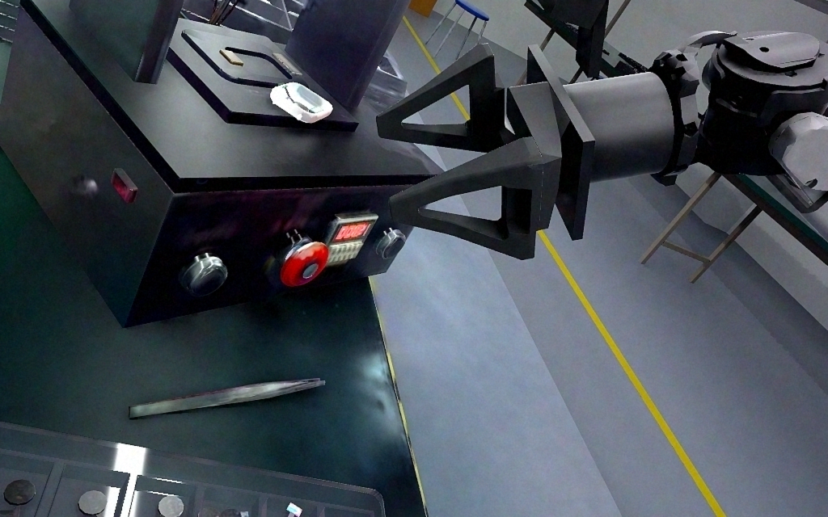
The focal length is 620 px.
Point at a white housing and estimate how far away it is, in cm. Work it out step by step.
Location: (286, 94)
Opposite edges: (275, 86), (324, 117)
Apparent size = √((324 − 275)² + (117 − 86)²) = 58 px
Real size ≈ 4.2 cm
Distance from the camera = focal length × real size / apparent size = 620 × 4.2 / 58 = 44.9 cm
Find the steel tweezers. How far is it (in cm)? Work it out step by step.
Location: (229, 395)
Opposite edges: (128, 411), (325, 381)
Apparent size = √((325 − 128)² + (411 − 381)²) = 199 px
Real size ≈ 13.0 cm
Distance from the camera = focal length × real size / apparent size = 620 × 13.0 / 199 = 40.5 cm
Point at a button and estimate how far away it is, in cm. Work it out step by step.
Location: (210, 276)
Opposite edges: (194, 292), (223, 270)
Apparent size = √((223 − 194)² + (292 − 270)²) = 36 px
Real size ≈ 2.3 cm
Distance from the camera = focal length × real size / apparent size = 620 × 2.3 / 36 = 39.6 cm
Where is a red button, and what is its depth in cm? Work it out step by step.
Location: (305, 266)
Opposite edges: (285, 284), (324, 244)
Apparent size = √((324 − 285)² + (284 − 244)²) = 56 px
Real size ≈ 4.1 cm
Distance from the camera = focal length × real size / apparent size = 620 × 4.1 / 56 = 45.4 cm
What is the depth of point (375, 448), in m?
0.429
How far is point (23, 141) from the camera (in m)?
0.454
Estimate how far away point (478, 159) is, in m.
0.308
